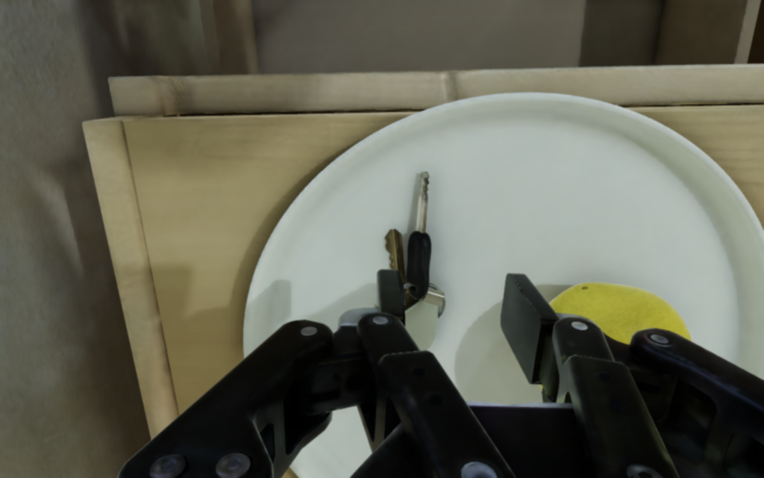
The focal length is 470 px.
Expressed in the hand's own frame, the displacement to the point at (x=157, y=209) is 13.6 centimetres left, 1.2 centimetres up and 7.5 centimetres forward.
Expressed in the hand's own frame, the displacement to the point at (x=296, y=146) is 6.4 centimetres left, 4.4 centimetres up and 7.2 centimetres forward.
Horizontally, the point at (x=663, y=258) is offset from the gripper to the right.
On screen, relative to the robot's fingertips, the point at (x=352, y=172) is higher.
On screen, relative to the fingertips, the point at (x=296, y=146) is higher.
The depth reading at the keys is 22.4 centimetres.
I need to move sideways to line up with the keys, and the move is 0.7 centimetres left.
